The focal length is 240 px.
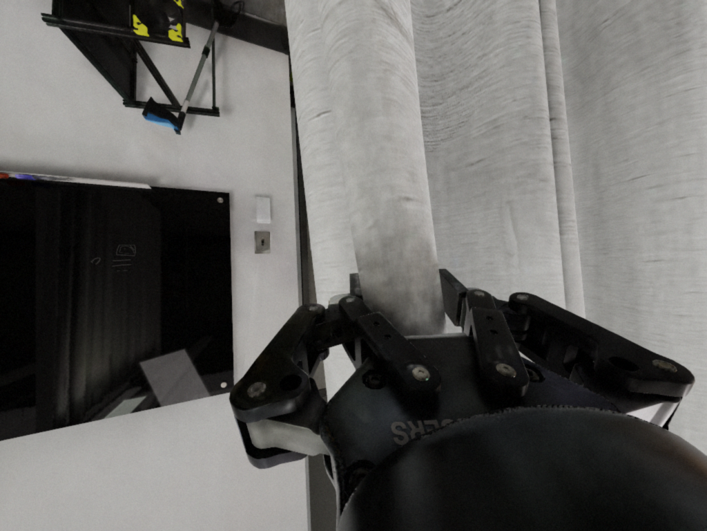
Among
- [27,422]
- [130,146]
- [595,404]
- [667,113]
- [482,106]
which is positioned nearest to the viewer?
[595,404]

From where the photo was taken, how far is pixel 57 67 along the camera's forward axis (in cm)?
94.8

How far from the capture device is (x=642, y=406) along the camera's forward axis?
7.0 cm

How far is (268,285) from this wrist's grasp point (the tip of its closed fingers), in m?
1.115

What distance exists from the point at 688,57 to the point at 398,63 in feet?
1.610

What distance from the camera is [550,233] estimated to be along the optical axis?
194 millimetres

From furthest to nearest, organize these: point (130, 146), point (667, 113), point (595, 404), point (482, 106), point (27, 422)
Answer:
point (130, 146) > point (27, 422) > point (667, 113) > point (482, 106) > point (595, 404)

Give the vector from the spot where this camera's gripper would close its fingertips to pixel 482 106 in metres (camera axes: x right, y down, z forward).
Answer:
(0.086, -0.157, 0.046)

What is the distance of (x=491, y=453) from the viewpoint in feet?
0.111

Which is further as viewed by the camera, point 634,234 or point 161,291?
point 161,291

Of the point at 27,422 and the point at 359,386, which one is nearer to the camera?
the point at 359,386

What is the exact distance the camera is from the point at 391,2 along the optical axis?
13.2 centimetres

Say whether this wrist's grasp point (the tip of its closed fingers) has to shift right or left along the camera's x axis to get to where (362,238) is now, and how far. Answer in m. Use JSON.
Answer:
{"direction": "left", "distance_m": 0.026}

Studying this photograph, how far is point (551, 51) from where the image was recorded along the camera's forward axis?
0.687ft

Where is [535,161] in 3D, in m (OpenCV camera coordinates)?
(0.149, -0.085, 0.197)

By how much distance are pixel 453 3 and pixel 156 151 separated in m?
1.282

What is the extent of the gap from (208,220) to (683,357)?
1.377 m

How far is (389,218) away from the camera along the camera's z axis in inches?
4.61

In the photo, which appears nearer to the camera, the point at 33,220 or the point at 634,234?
the point at 634,234

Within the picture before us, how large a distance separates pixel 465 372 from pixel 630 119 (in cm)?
54.4

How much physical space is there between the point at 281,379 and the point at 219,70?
5.308ft

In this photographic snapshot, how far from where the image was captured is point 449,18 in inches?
9.37

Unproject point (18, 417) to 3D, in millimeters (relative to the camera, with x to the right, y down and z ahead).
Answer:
(-1125, 509, 808)

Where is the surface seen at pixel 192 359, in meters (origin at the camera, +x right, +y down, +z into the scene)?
(-0.679, 0.394, 1.014)

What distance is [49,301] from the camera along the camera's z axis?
86.2 cm

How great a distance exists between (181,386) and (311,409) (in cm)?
123.6

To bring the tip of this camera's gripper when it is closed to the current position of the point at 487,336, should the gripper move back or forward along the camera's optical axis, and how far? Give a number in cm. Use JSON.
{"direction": "back", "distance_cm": 8.6}
